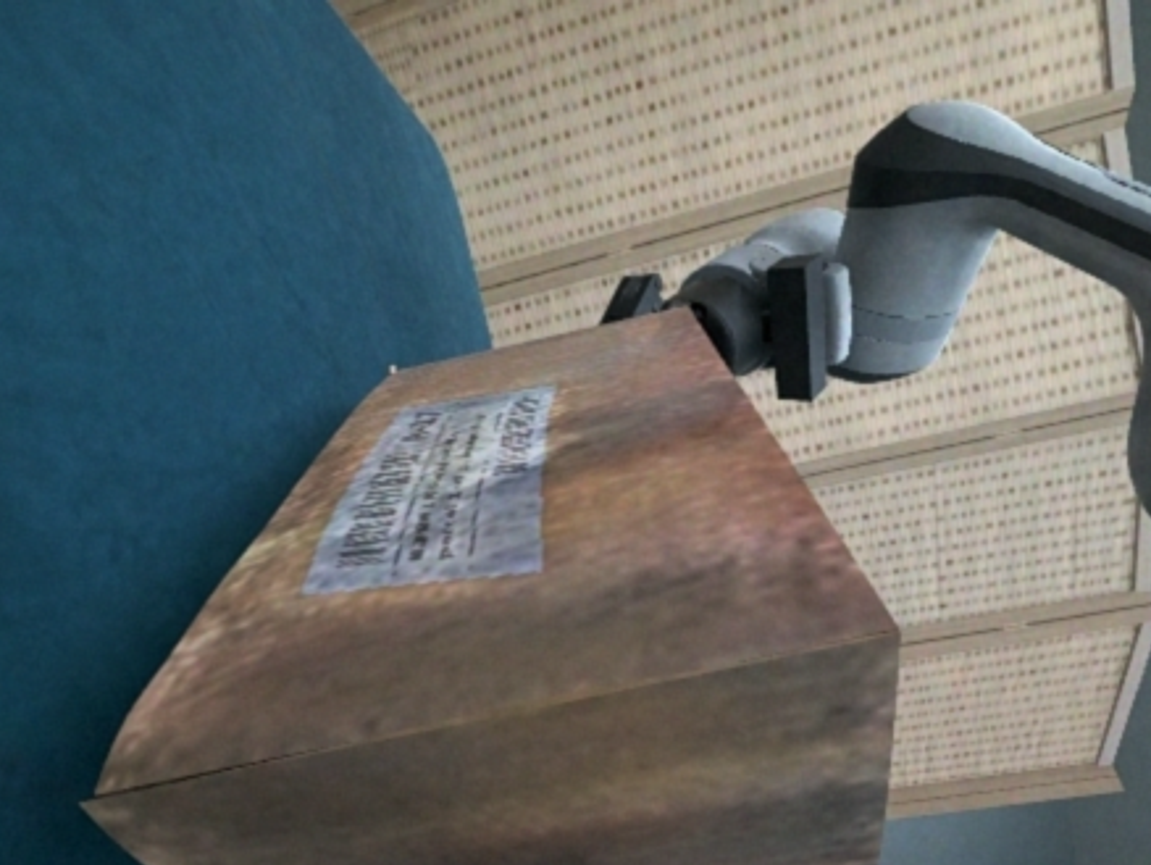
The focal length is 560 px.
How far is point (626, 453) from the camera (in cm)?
16.6
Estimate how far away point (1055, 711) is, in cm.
121.2
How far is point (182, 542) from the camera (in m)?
0.191
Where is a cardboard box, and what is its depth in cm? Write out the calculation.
Location: (411, 661)
Edges: (152, 678), (882, 601)
Size in the image = √((882 - 152)² + (678 - 601)²) = 734 px
True size ≈ 15.6 cm
Distance from the camera = focal length × true size / size in the image = 560 × 15.6 / 734 = 11.9 cm
